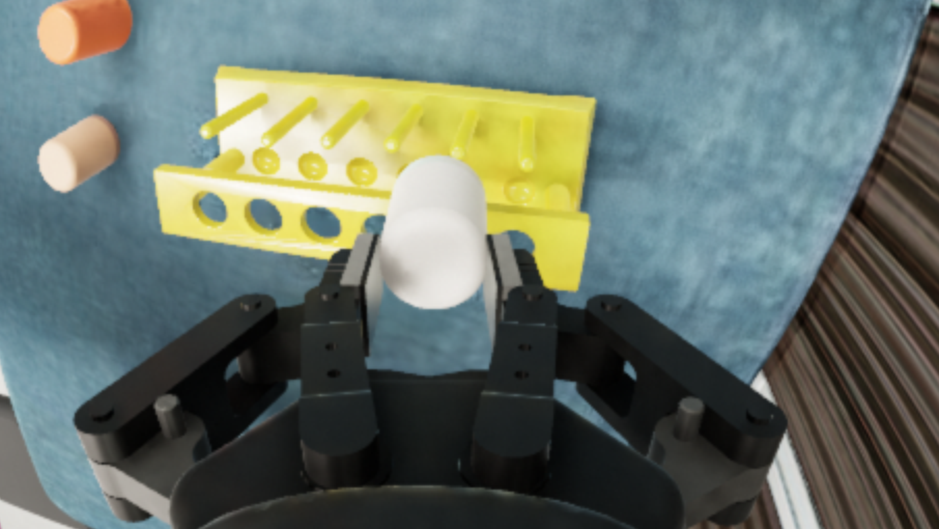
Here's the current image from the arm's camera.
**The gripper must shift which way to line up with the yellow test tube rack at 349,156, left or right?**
Easy: left.

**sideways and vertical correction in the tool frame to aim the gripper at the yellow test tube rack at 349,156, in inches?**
It's 2.1 inches to the left and 0.6 inches down.

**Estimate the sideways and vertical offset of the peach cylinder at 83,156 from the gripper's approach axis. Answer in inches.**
Aligning the claw with the peach cylinder at 83,156 in the tool frame takes 9.4 inches to the left and 0.5 inches down.

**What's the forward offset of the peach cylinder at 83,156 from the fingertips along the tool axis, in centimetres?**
18.3 centimetres.

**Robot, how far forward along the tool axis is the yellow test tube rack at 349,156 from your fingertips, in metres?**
Approximately 0.181 metres.

